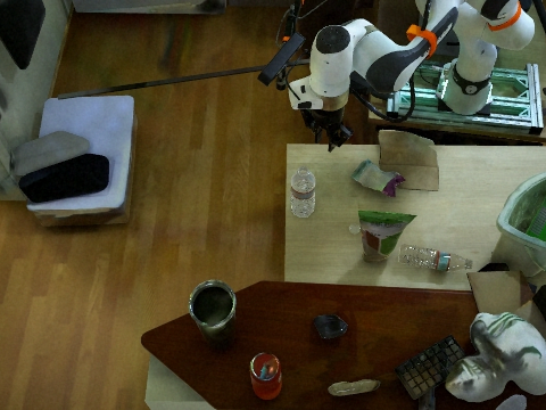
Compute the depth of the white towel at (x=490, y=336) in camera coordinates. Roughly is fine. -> Roughly 5 feet
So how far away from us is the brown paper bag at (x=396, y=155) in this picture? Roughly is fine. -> Roughly 6 feet
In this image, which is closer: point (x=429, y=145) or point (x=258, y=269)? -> Point (x=429, y=145)
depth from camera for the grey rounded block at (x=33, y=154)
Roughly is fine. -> Roughly 9 feet
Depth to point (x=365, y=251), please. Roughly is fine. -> Roughly 6 feet
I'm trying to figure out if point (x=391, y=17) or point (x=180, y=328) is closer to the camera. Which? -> Point (x=180, y=328)
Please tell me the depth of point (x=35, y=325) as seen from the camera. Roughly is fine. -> Roughly 9 feet
